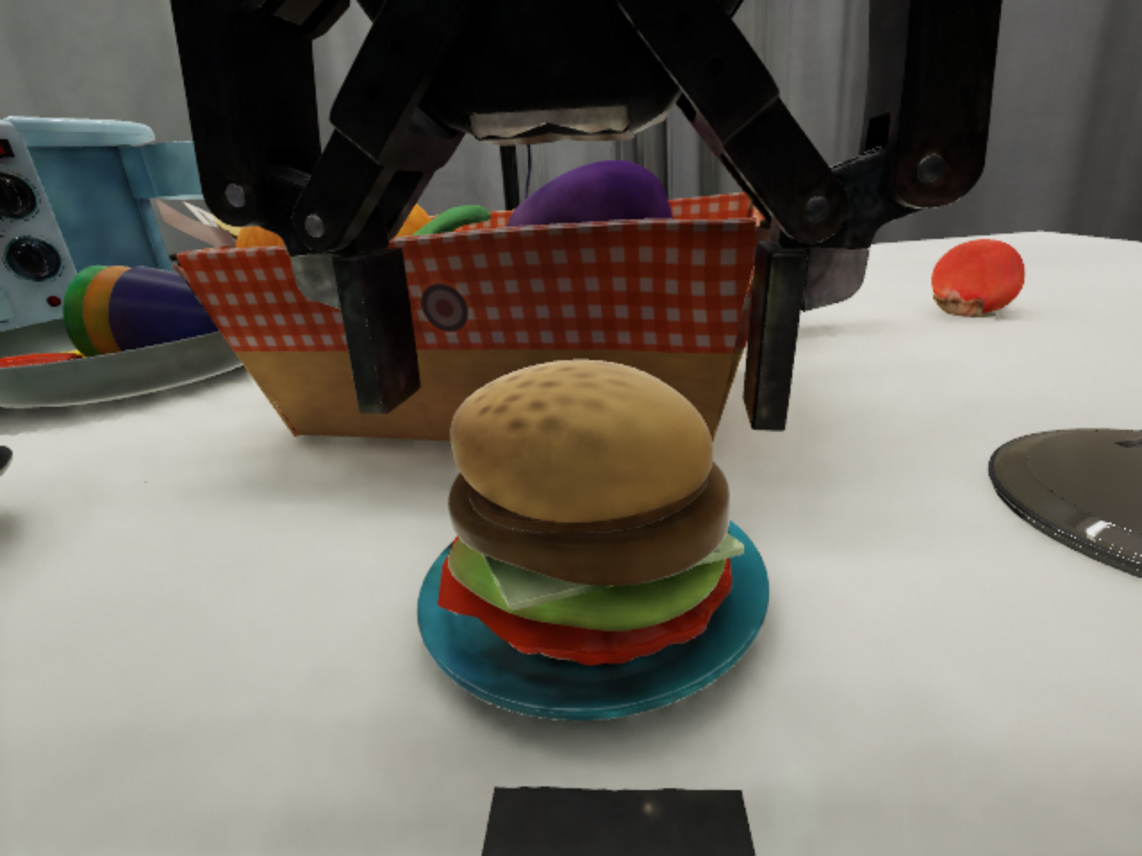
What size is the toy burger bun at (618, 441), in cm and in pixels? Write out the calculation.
Real size ≈ 6.0 cm
Edge pixels: (451, 441), (711, 441)
Size in the image = 711 - 451 = 260 px
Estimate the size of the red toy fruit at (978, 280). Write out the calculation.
Real size ≈ 5.6 cm
Edge pixels: (978, 238), (978, 316)
Size in the image = 316 - 238 = 78 px
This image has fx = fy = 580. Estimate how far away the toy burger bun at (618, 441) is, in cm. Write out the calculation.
Distance = focal length * real size / size in the image = 580 * 6.0 / 260 = 13.4 cm
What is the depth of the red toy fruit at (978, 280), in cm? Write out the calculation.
Distance = focal length * real size / size in the image = 580 * 5.6 / 78 = 41.6 cm
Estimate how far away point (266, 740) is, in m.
0.135
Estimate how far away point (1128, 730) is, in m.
0.120
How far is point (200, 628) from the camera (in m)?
0.173
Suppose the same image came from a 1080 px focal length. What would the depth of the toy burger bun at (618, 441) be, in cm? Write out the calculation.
Distance = focal length * real size / size in the image = 1080 * 6.0 / 260 = 24.9 cm
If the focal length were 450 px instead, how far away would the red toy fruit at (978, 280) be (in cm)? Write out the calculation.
Distance = focal length * real size / size in the image = 450 * 5.6 / 78 = 32.3 cm
